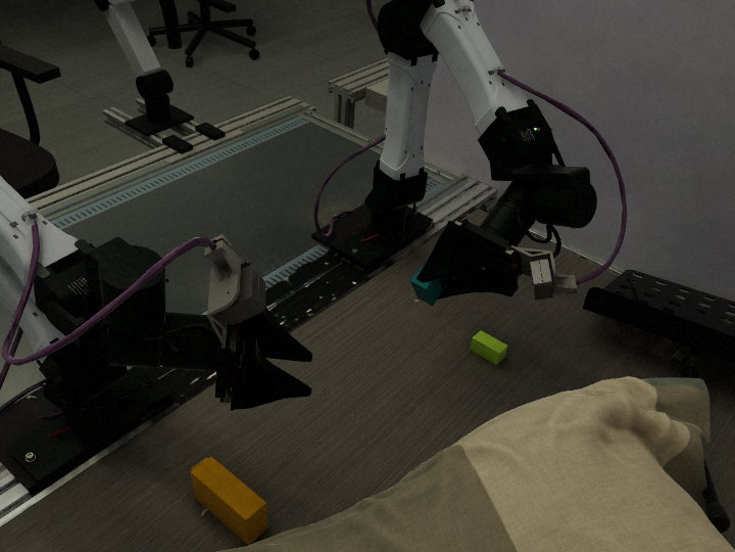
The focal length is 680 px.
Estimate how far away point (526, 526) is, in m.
0.558
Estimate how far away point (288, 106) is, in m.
1.642
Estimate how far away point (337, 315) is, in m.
1.101
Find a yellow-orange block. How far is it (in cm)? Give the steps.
Position in the image: (236, 498)
Edges: (193, 467), (264, 530)
Size in the image = √((264 - 193)² + (530 - 467)²) = 95 px
Physical size ≈ 11.2 cm
Distance = focal length × physical size / size in the image = 680 × 11.2 / 95 = 80.2 cm
